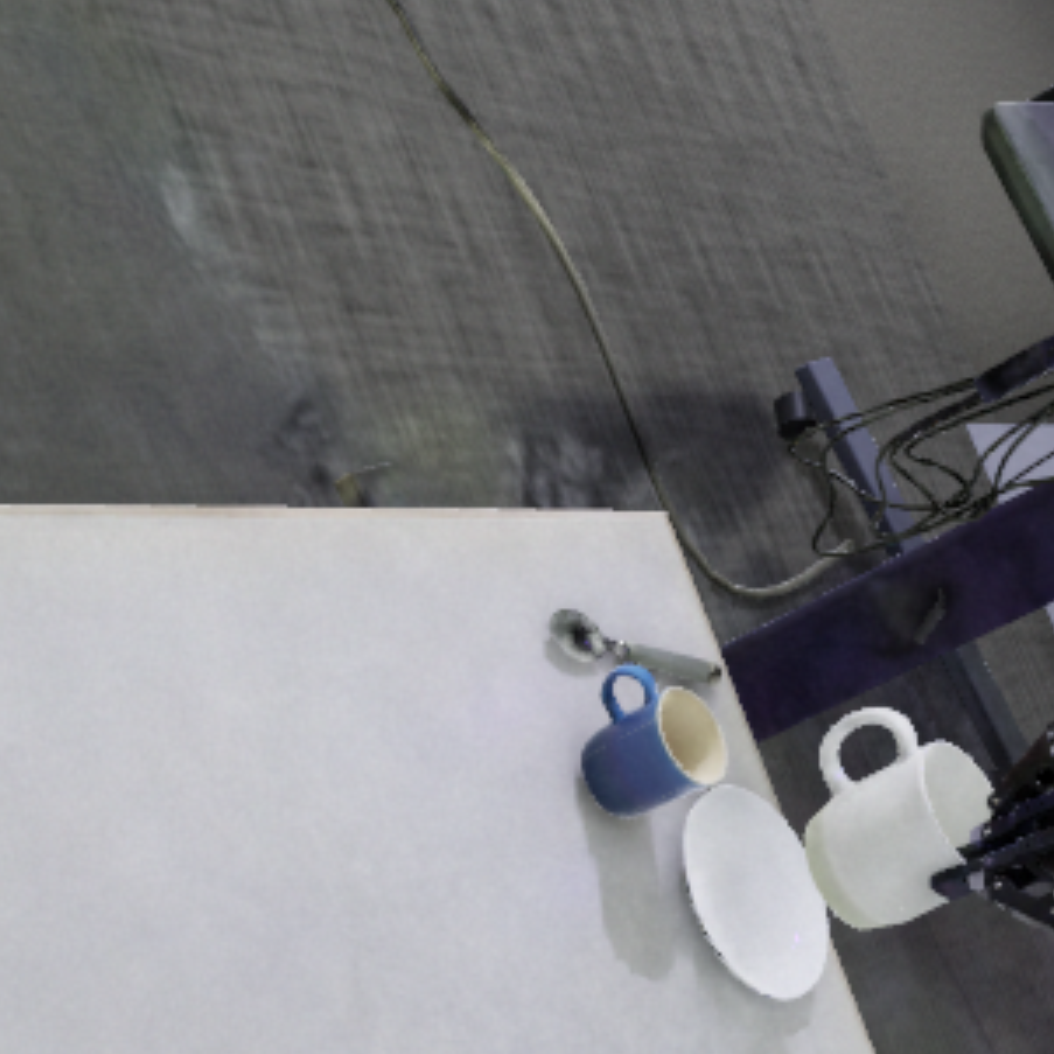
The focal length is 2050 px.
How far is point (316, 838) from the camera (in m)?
1.02
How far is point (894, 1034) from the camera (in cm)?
220.4
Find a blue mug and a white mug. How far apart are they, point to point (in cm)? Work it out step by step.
Blue mug: pixel (653, 761), depth ≈ 118.3 cm
White mug: pixel (926, 817), depth ≈ 116.6 cm
Offset across the image ≈ 15.9 cm
Depth offset = 118.3 − 116.6 = 1.7 cm
Total distance = √(offset across the image² + depth offset²) = √(15.9² + 1.7²) = 16.0 cm
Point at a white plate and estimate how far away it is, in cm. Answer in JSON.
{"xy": [754, 856], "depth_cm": 131.5}
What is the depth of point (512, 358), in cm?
215.6
